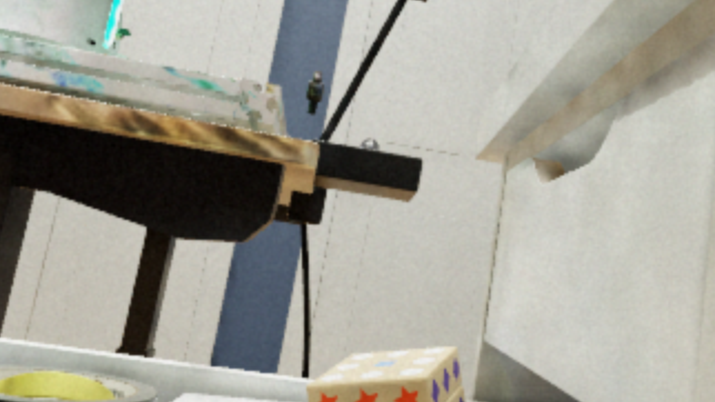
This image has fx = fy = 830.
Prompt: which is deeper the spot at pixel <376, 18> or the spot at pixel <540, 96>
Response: The spot at pixel <376, 18>.

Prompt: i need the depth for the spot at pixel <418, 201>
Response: Roughly 238 cm.

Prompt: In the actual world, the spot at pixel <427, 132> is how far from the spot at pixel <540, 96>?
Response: Roughly 203 cm.

